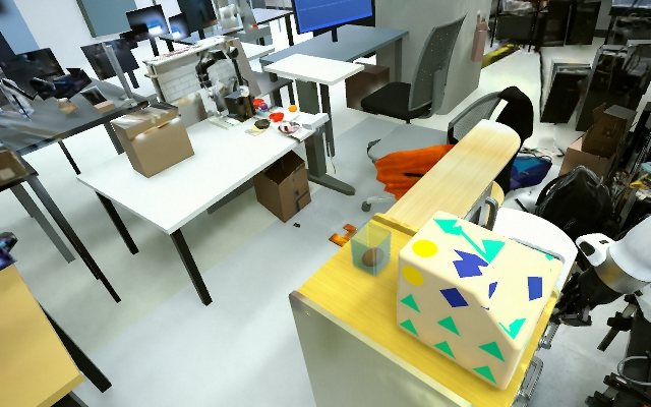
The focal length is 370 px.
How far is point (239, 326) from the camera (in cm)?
185.7
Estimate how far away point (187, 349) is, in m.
1.782
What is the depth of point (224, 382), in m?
1.637
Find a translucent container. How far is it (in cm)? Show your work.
Location: (376, 239)
Opposite edges: (369, 274), (371, 222)
Span in the image = sqrt((371 - 369)^2 + (274 - 222)^2) = 52 px
Real span: about 9.9 cm
Distance from the camera = focal length * real span / span in the image = 370 * 9.9 / 52 = 70.4 cm
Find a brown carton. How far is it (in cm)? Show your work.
Location: (150, 137)
Opposite edges: (141, 108), (167, 167)
Span in the image = sqrt((167 - 141)^2 + (167 - 108)^2) = 64 px
Real span: about 32.1 cm
Distance from the camera = focal length * real span / span in the image = 370 * 32.1 / 64 = 185.6 cm
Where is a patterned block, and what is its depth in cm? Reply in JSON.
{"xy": [447, 271], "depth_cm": 48.4}
